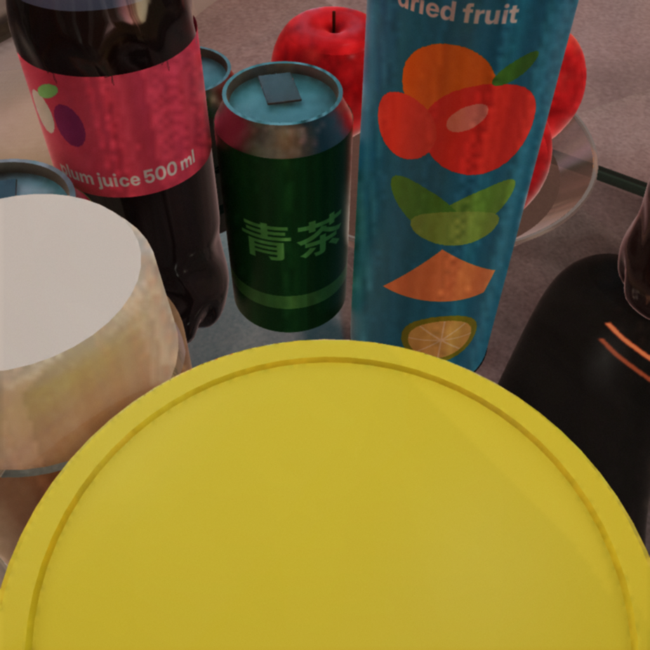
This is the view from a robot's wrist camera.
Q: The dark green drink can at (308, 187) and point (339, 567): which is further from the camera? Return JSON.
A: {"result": "dark green drink can at (308, 187)"}
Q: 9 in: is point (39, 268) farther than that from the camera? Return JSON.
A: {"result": false}
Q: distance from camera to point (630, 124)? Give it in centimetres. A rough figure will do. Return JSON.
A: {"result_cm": 120}
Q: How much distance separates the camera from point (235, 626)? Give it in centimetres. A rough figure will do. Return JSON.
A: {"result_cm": 8}
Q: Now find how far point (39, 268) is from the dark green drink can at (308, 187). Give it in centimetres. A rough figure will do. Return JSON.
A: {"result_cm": 19}
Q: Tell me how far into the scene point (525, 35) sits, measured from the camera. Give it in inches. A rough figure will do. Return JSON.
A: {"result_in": 9}
